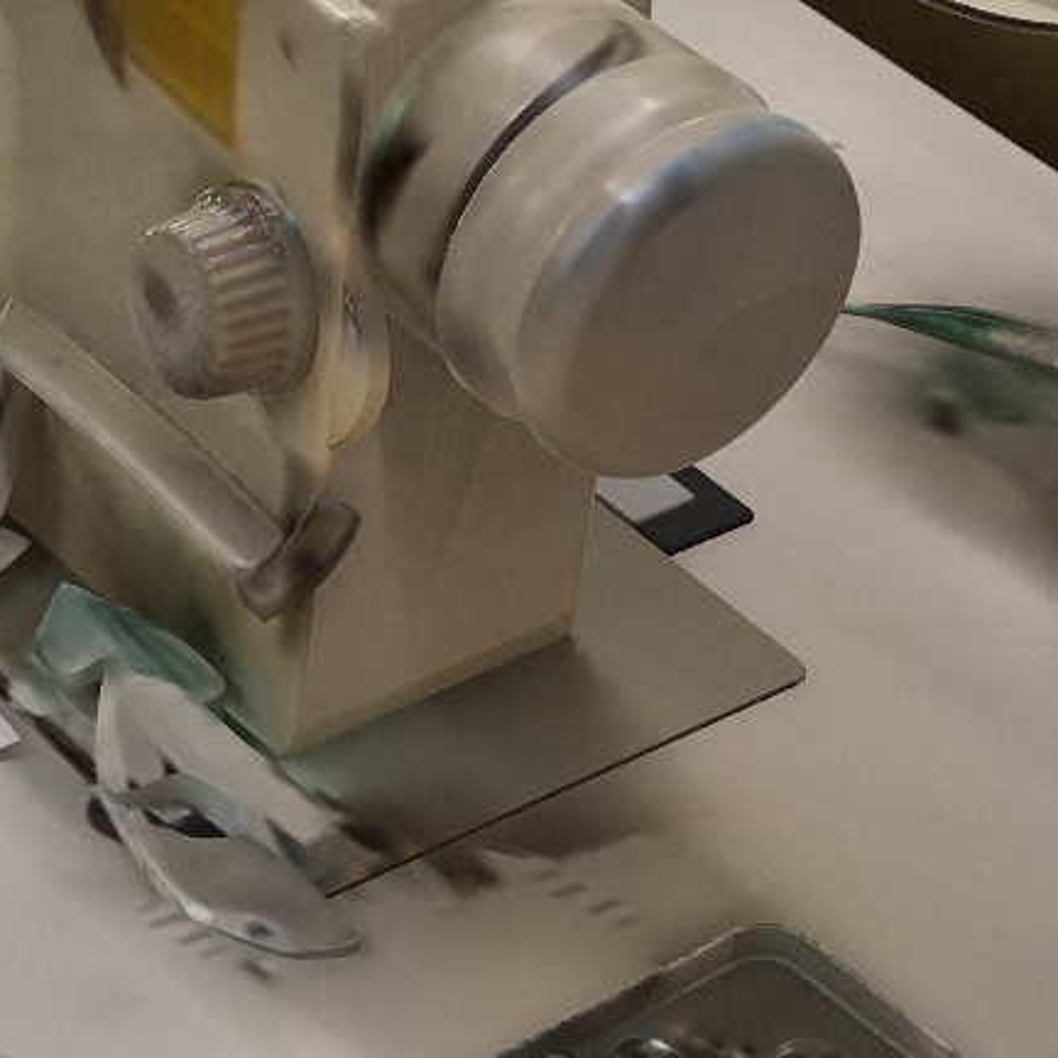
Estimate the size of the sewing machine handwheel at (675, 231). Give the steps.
Physical span ≈ 8.7 cm
Endpoints: (529, 430), (768, 106)
Apparent span = √((768 − 529)² + (430 − 106)²) = 403 px
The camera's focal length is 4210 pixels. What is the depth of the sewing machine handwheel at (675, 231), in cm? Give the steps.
Distance = focal length × physical span ÷ apparent span = 4210 × 8.7 ÷ 403 = 90.9 cm
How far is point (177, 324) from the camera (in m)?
0.96
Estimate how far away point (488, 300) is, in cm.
90.9
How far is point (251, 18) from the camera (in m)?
0.95
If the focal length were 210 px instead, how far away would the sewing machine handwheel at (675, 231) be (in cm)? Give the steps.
Distance = focal length × physical span ÷ apparent span = 210 × 8.7 ÷ 403 = 4.5 cm
